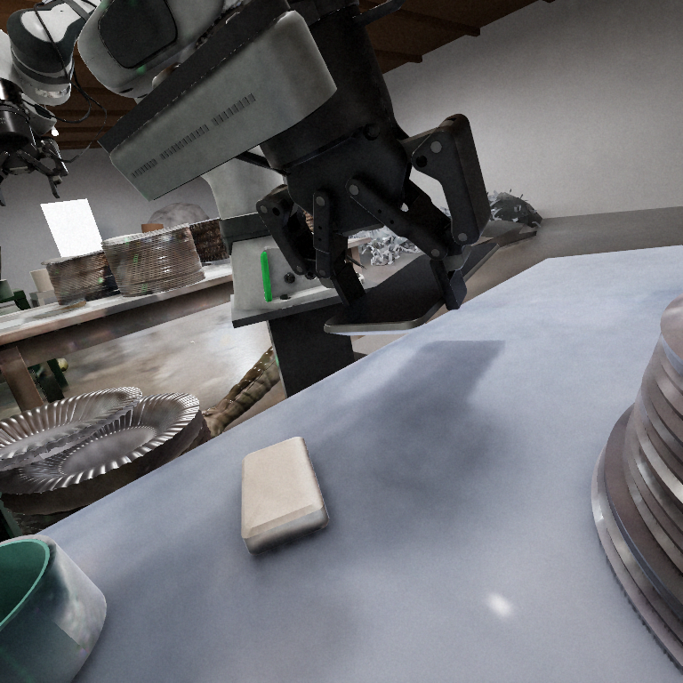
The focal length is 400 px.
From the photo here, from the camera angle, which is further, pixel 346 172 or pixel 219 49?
pixel 346 172

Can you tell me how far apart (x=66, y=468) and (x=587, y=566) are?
0.51m

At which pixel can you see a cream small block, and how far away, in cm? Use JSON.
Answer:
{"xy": [272, 506], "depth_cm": 20.2}

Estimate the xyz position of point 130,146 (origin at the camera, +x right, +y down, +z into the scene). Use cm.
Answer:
(-9.1, -8.4, 17.2)

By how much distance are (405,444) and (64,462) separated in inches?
17.00

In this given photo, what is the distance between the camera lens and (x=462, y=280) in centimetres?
25.5

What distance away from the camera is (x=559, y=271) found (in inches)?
20.29

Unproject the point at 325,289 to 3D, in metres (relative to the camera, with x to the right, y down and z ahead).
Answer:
(-0.025, -0.082, 0.632)

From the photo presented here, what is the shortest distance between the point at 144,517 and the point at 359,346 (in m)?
1.15

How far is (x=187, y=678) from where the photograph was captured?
14.7 cm

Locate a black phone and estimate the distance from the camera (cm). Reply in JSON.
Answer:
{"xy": [397, 302], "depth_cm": 26.2}

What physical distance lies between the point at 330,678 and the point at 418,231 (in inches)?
7.89

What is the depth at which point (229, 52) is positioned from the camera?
122 mm

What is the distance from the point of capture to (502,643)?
0.13m

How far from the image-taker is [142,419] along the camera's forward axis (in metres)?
0.54

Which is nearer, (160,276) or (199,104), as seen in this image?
(199,104)

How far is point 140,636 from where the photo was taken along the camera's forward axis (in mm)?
169

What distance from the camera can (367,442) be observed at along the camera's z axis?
26.1 centimetres
